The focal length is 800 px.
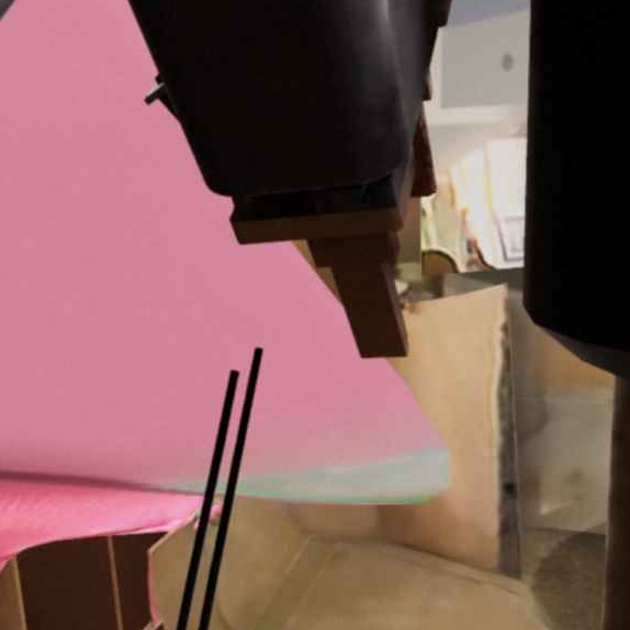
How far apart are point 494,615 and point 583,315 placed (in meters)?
0.792

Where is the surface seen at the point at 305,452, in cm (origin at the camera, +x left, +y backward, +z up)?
(0.7, -56.7, -9.7)

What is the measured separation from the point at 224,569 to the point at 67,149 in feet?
1.671

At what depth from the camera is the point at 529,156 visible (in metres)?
0.197

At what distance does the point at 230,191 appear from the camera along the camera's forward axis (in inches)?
6.43

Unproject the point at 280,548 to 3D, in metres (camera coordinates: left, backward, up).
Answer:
(0.044, -1.022, -0.297)

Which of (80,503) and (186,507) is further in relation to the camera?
(186,507)

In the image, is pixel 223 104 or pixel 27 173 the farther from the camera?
pixel 27 173

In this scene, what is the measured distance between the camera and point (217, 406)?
600 mm

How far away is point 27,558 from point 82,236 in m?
0.967

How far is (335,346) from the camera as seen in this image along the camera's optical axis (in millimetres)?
548

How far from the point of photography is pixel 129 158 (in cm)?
61.5

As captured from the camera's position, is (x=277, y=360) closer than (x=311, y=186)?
No

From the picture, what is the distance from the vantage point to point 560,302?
0.583ft

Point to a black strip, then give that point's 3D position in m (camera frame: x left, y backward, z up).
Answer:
(195, 555), at (0.049, -0.331, -0.099)

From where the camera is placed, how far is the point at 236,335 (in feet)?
1.909

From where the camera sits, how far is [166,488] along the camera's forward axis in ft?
2.144

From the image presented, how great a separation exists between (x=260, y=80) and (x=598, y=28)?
0.068 meters
